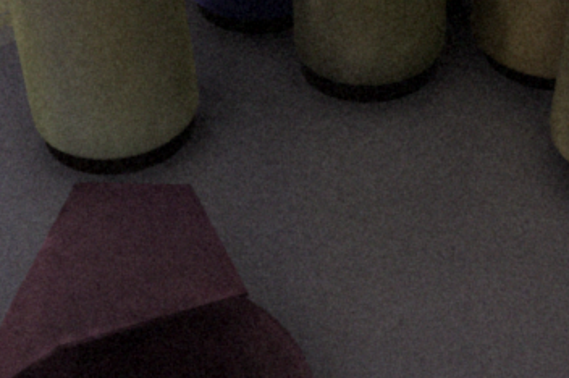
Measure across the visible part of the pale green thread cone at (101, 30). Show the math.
Real size ≈ 4.0 cm
Edge pixels: (16, 44), (187, 16)
Size in the image = √((187 - 16)² + (44 - 16)²) = 173 px
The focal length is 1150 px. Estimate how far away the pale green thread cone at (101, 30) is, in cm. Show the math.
Depth = focal length × real size / size in the image = 1150 × 4.0 / 173 = 26.6 cm
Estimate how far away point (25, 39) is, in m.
0.26
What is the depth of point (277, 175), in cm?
27.7
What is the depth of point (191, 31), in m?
0.32
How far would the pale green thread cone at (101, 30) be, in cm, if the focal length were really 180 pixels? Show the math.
Depth = focal length × real size / size in the image = 180 × 4.0 / 173 = 4.2 cm
